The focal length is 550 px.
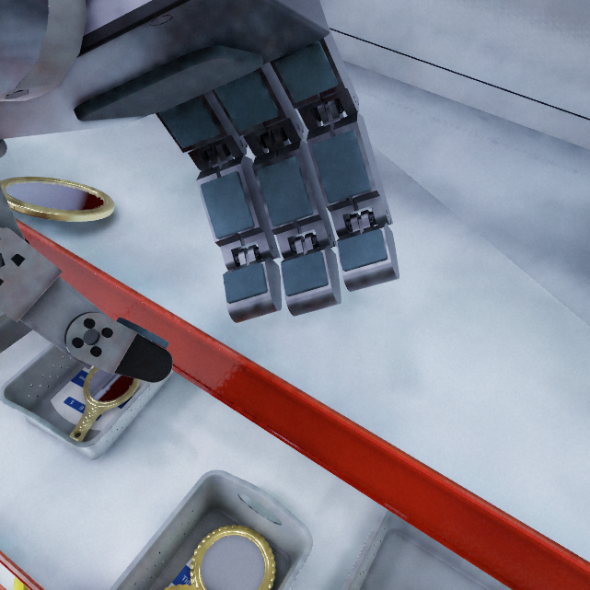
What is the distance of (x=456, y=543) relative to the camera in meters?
0.298

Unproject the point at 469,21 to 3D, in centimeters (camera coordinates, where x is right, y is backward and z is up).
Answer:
(19.7, -61.7, 30.8)

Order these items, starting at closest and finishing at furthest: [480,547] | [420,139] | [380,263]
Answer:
[380,263]
[480,547]
[420,139]

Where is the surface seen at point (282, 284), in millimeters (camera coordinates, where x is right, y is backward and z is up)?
(-9, -402, 7)

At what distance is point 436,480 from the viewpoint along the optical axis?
28.1 centimetres

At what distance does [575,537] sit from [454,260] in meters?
0.220

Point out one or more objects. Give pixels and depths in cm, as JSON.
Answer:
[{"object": "gray tray", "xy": [150, 572], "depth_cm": 54.0}, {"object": "gold hand mirror", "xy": [225, 567], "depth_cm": 56.6}]

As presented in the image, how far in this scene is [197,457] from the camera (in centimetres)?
65.6

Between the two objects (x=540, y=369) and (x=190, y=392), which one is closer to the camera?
(x=540, y=369)

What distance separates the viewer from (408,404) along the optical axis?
0.341 m

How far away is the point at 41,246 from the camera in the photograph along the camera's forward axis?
373 mm

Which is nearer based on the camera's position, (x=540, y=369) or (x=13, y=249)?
(x=13, y=249)

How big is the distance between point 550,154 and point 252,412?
467mm

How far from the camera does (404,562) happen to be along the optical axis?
599mm

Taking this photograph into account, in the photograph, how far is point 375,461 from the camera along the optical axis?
30.0 centimetres

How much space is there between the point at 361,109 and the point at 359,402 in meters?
0.400

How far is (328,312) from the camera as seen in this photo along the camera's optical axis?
15.28 inches

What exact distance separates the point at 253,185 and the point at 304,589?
17.92 inches
